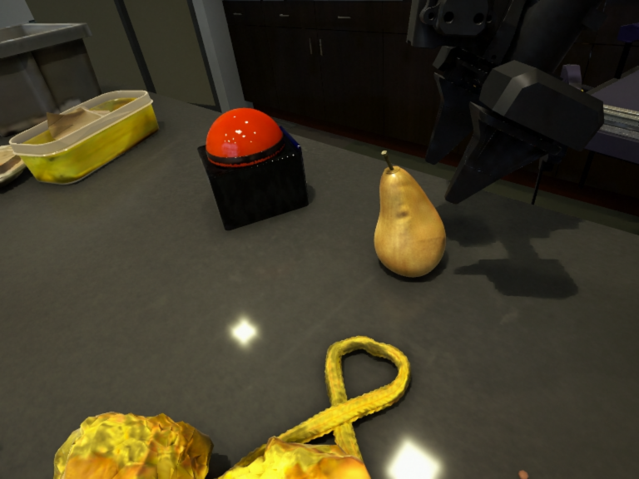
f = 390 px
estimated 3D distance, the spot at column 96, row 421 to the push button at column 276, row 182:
29.9 cm.
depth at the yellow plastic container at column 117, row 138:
66.2 cm.
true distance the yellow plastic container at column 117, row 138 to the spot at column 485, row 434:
67.4 cm.
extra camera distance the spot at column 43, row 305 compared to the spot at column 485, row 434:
14.4 cm.
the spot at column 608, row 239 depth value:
37.9 cm.
